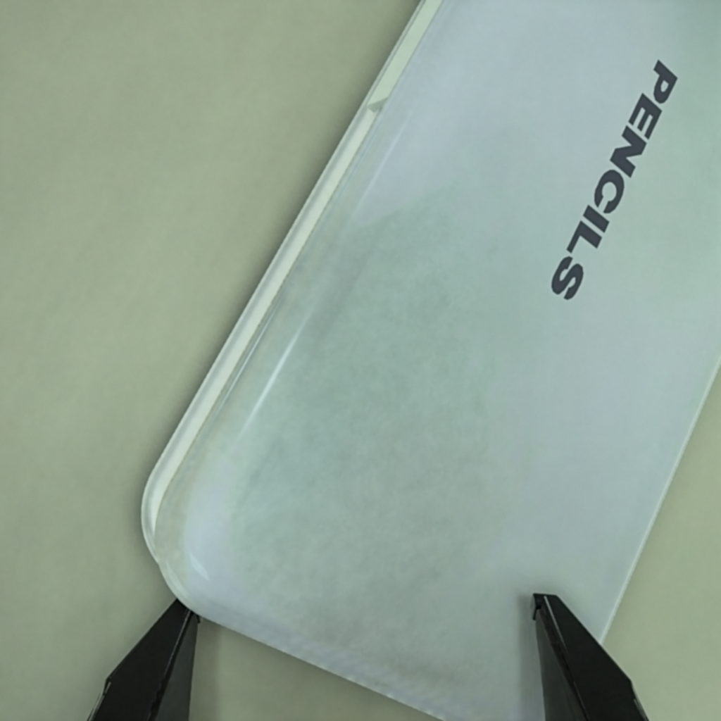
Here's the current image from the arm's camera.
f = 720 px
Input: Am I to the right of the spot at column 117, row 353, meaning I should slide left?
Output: yes
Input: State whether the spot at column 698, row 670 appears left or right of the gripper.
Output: right
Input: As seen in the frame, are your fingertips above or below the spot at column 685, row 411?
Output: below
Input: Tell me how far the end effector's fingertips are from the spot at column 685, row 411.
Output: approximately 73mm
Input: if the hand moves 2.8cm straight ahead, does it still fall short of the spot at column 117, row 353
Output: yes
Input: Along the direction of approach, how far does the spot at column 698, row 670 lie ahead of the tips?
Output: approximately 24mm
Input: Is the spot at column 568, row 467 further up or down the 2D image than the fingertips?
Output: up
